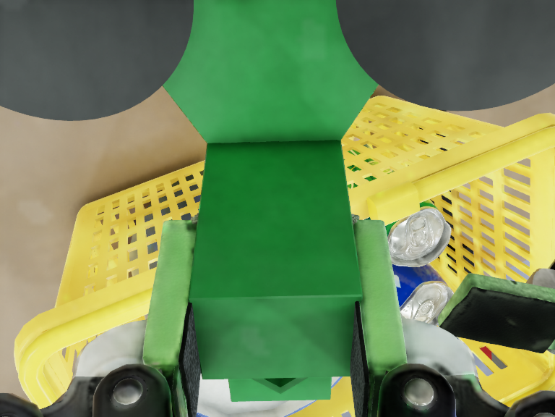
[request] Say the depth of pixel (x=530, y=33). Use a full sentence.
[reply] The distance between the lens and pixel (x=530, y=33) is 9.1cm.
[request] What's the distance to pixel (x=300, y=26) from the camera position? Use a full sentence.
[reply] Pixel (x=300, y=26) appears at a camera distance of 13.4cm.
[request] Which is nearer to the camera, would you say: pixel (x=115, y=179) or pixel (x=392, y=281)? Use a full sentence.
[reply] In the depth comparison of pixel (x=115, y=179) and pixel (x=392, y=281), the closer one is pixel (x=392, y=281).
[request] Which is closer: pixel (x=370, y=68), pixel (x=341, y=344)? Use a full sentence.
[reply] In this photo, of pixel (x=370, y=68) and pixel (x=341, y=344), the one closer to the camera is pixel (x=370, y=68).
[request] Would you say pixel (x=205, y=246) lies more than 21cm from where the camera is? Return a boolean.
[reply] false
